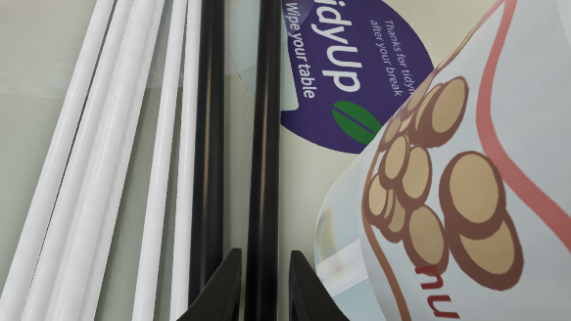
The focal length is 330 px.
### How far back from the lens is the spot at x=412, y=260?
1. 0.06 m
2. 0.04 m
3. 0.11 m
1

### Range to the white straw at x=104, y=175?
1. 0.03 m
2. 0.11 m
3. 0.06 m
2

### The black straw at x=269, y=121 vs the spot at x=410, y=145, which is nearer the lens?
1. the spot at x=410, y=145
2. the black straw at x=269, y=121
1

### Which one is deeper in the image, the spot at x=400, y=26 or the spot at x=265, y=30?
1. the spot at x=265, y=30
2. the spot at x=400, y=26
2

### which is deeper the spot at x=266, y=121 or the spot at x=74, y=259
1. the spot at x=74, y=259
2. the spot at x=266, y=121
2

### Need depth of the spot at x=347, y=109 from the camera.
1. 1.50 m
2. 0.71 m
3. 0.34 m
4. 0.16 m
4

### how far is the spot at x=410, y=145 from the spot at x=347, y=109 in real life
1. 0.15 m
2. 0.38 m
3. 0.24 m
4. 0.10 m
4

### I'd like to know the distance between the black straw at x=269, y=121 and the white straw at x=104, y=175.
1. 0.03 m
2. 0.06 m
2

